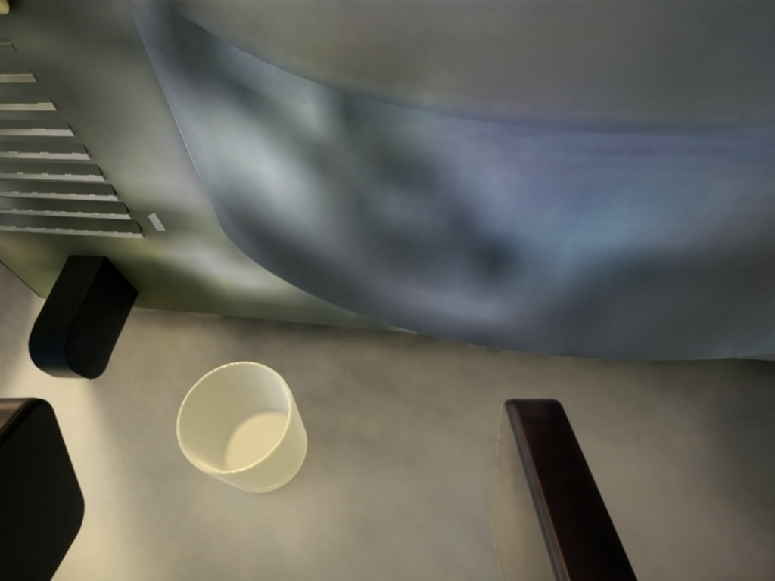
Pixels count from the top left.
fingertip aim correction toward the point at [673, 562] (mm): right by 109; down by 113
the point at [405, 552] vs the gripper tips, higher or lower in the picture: lower
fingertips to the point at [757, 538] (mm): 190
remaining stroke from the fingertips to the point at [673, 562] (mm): 70
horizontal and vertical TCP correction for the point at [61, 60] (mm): left by 61; up by 42
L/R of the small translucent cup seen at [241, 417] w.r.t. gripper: left
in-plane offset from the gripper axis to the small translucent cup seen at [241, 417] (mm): left by 43; down by 92
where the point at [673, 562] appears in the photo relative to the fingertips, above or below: below
